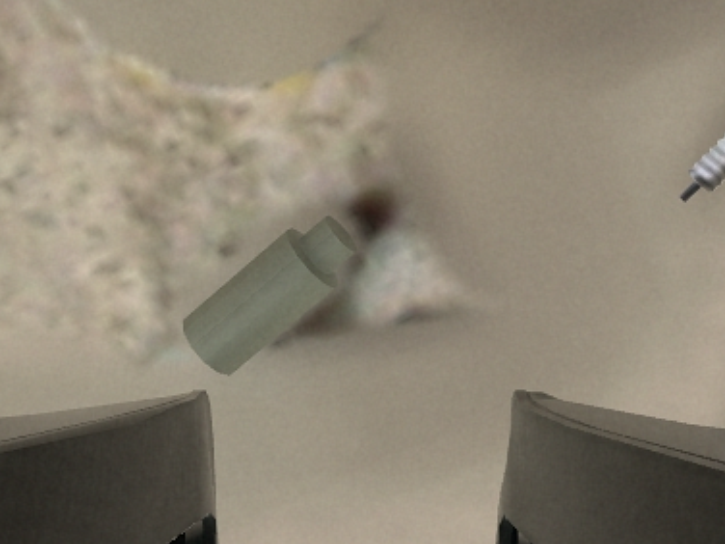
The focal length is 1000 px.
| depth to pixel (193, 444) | 74 mm |
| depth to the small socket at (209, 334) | 337 mm |
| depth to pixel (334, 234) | 328 mm |
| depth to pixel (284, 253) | 329 mm |
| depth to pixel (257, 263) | 335 mm |
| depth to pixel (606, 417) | 65 mm |
